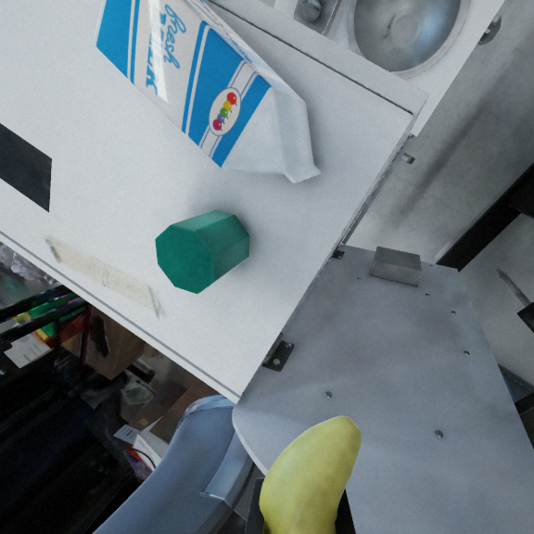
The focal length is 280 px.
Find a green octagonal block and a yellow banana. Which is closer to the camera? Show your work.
Green octagonal block: at (190, 260), depth ≈ 14.9 cm
Yellow banana: at (317, 472), depth ≈ 10.2 cm
Comparison: 10.2 < 14.9
Closer to the camera: yellow banana
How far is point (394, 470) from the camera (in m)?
0.212
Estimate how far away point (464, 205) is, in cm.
85.7
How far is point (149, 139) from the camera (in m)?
0.175
